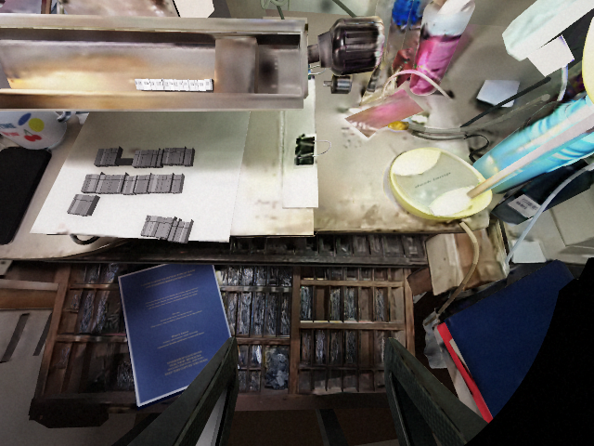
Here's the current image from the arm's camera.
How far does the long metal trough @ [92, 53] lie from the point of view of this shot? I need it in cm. 13.9
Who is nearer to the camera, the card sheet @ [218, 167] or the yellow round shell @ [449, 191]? card sheet
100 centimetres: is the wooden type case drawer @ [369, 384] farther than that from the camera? no
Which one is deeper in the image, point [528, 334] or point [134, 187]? point [528, 334]
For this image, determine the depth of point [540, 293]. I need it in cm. 45.9
